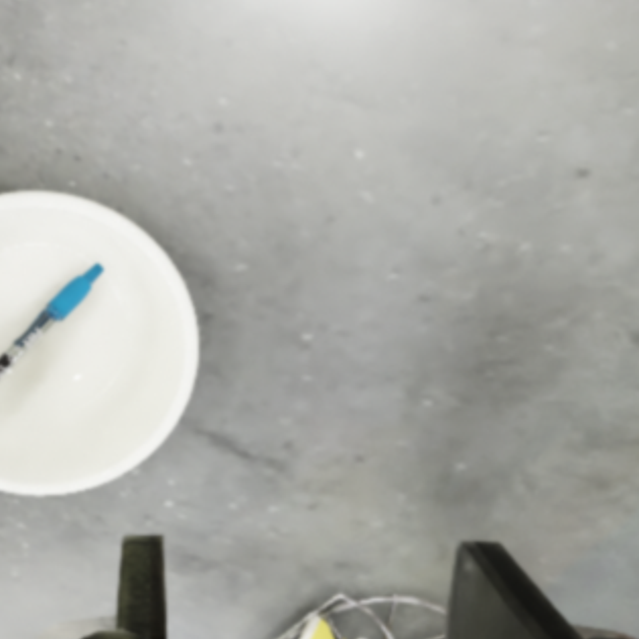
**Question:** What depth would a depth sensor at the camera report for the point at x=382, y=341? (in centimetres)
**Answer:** Its depth is about 47.6 cm.

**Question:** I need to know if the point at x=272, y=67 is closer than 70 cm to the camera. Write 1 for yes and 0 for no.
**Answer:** 1

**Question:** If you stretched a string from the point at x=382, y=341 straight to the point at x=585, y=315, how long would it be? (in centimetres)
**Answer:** About 10.2 cm apart.

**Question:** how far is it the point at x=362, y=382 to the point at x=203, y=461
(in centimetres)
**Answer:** Looks like 8.9 cm.

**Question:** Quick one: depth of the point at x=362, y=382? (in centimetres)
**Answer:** I'd estimate 48.0 cm.

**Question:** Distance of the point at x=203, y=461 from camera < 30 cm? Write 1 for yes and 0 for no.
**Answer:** 0

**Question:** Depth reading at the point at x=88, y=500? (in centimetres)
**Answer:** Estimated at 46.3 cm.

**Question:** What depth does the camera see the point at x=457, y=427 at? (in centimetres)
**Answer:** Somewhere near 50.2 cm.

